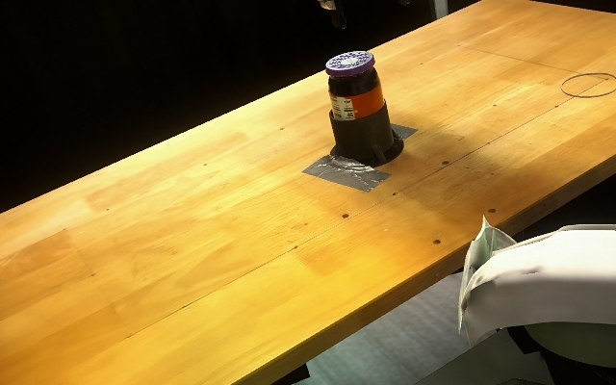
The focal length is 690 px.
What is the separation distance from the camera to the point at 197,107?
142.7 cm

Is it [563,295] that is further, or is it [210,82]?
[210,82]

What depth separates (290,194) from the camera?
92.6 cm

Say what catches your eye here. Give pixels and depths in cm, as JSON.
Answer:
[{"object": "black round holder", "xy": [352, 166], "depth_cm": 94.5}, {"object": "dark jar", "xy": [363, 90], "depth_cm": 90.2}]

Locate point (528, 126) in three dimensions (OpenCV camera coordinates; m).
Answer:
(0.299, -0.089, 0.939)

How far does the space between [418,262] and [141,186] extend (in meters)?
0.485

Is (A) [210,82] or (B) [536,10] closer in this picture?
(B) [536,10]

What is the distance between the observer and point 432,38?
4.291 feet

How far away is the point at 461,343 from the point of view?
181.1cm

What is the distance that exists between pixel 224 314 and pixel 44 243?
0.358 meters

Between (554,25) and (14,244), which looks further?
(554,25)

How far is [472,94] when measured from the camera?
1062 mm

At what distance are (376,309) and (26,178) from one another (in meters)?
0.895

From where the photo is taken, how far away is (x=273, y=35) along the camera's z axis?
151.4cm

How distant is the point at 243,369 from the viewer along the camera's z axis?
663mm

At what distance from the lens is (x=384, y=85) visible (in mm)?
1169

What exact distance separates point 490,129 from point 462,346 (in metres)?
0.985

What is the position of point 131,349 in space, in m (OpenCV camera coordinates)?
(-0.184, 0.164, 0.725)
